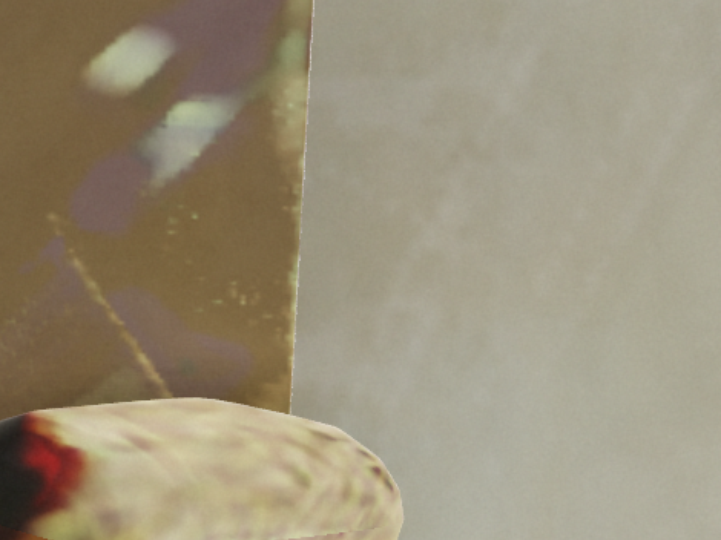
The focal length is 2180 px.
### Tell me the distance between the camera and the spot at (267, 419). Answer in cm.
About 42.2 centimetres.

### how far is the spot at (160, 460) from the spot at (129, 419) in real life
Answer in cm.
About 1.6 centimetres.

### What's the range from the camera to the spot at (129, 419) in cm?
About 40.5 centimetres.

### Checking: how far is the spot at (267, 419) from the spot at (325, 451) in cm?
About 1.4 centimetres.

### Looking at this photo, what's the depth of the spot at (325, 451) in cm?
About 41.7 centimetres.

